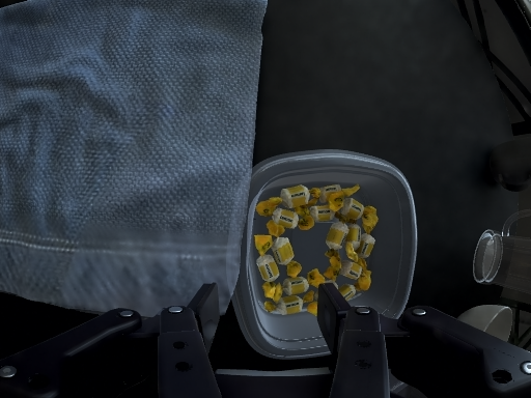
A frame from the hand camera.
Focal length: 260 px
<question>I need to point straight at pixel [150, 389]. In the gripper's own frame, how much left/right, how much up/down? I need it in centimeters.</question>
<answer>The in-plane displacement from the gripper axis to pixel [150, 389] amounts to 12.3 cm left and 15.1 cm down.</answer>
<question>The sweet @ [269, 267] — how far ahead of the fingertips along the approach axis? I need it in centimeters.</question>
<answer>9.6 cm.</answer>
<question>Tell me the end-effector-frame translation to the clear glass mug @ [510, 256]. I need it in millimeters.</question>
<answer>The gripper should go 370 mm right, 36 mm down and 136 mm forward.</answer>
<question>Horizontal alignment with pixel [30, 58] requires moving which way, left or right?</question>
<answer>Pixel [30, 58]? left.</answer>
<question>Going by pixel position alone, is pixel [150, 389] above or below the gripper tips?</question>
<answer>In the photo, pixel [150, 389] is below the gripper tips.</answer>
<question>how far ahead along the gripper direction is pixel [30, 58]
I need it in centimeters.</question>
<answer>3.9 cm forward.</answer>
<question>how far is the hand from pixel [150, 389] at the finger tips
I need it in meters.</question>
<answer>Roughly 0.210 m.</answer>
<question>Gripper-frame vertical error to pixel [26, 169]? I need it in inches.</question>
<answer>The up/down offset of pixel [26, 169] from the tool axis, in the gripper's frame, is 3.1 in up.</answer>
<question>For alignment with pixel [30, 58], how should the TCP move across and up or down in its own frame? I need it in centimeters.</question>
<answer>Aligning the claw with pixel [30, 58] in the end effector's frame takes 24.7 cm left and 19.9 cm up.</answer>
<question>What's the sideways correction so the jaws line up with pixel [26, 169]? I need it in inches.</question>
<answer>Best guess: 8.8 in left.</answer>
